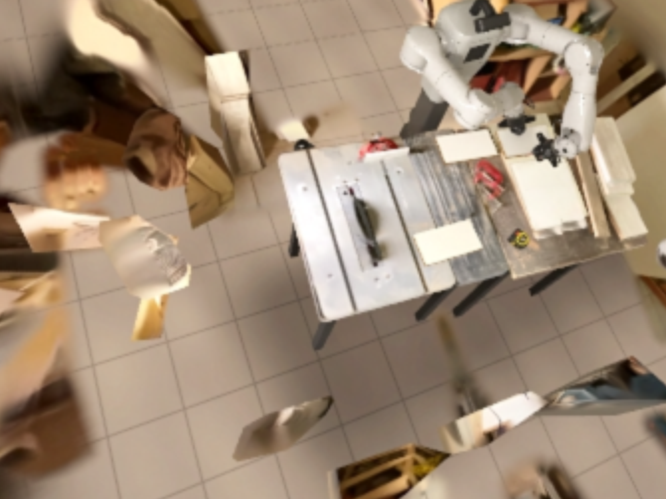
The long brown plank at (587, 177) is at a depth of 2.29m.
The distance between the lens and the white board at (448, 239) is 2.14m.
From the lens, point (575, 88) is about 1.92m away.
In this photo, of point (440, 114) and point (432, 62), the one closer to the camera is point (432, 62).
Point (621, 199) appears at a camera distance of 2.28m.
The picture puts point (412, 122) at a depth of 2.51m.
Straight-line distance, the white board at (448, 239) to point (583, 211): 0.59m.
